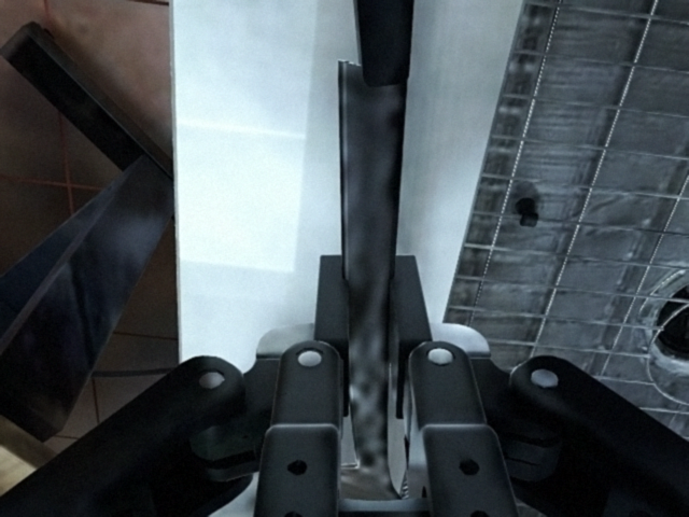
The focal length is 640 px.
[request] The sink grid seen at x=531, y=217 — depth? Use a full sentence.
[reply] The camera depth at the sink grid seen at x=531, y=217 is 43.4 centimetres.
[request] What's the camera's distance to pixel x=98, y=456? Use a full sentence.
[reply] Seen from the camera, pixel x=98, y=456 lies at a depth of 10.2 centimetres.
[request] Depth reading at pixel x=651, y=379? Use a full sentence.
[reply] The camera's distance to pixel x=651, y=379 comes out to 51.3 centimetres.
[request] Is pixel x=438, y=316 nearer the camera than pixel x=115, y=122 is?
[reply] Yes.
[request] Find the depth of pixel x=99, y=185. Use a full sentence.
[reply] The z-distance from the camera to pixel x=99, y=185 is 120.2 centimetres.
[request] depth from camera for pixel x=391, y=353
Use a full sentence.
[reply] The photo places pixel x=391, y=353 at a depth of 15.2 centimetres.
